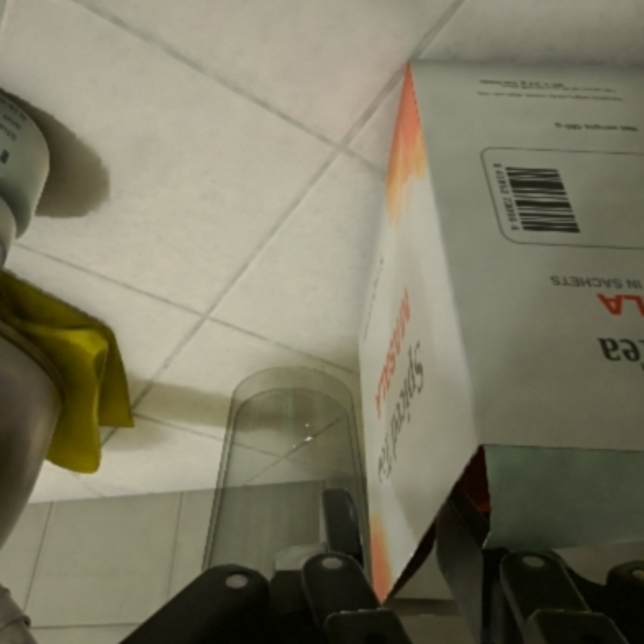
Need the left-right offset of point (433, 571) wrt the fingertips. Right 1.9 cm
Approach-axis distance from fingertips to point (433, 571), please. About 2.6 cm
